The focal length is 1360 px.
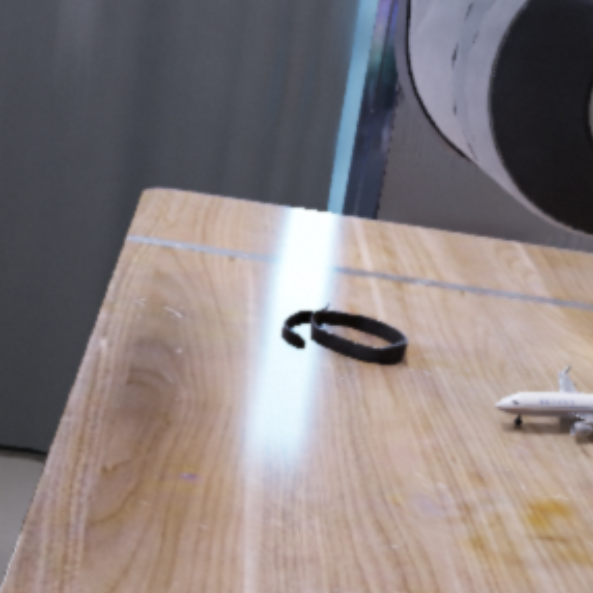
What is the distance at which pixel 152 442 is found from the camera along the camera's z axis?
79.1cm

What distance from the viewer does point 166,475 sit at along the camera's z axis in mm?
751

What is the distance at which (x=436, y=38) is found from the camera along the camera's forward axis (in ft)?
1.539

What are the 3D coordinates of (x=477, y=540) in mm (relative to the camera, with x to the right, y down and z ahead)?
(98, 132, 733)

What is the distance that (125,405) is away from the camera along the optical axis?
0.838 meters

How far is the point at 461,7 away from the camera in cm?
44.8

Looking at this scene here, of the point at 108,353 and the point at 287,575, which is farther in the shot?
the point at 108,353

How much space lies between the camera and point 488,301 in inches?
47.03

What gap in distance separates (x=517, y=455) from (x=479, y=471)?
0.046 m

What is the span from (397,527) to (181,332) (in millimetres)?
303

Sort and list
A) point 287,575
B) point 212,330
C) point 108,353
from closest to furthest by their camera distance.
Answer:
point 287,575
point 108,353
point 212,330

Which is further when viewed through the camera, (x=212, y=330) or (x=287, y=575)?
(x=212, y=330)

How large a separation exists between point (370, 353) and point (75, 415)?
0.826 feet

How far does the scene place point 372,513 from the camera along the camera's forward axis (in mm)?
745

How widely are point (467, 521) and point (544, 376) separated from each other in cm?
28.9

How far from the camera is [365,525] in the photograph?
730mm

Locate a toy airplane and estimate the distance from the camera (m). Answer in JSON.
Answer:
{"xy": [585, 403], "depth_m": 0.914}

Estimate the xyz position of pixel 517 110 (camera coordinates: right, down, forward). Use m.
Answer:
(0.065, -0.055, 0.397)
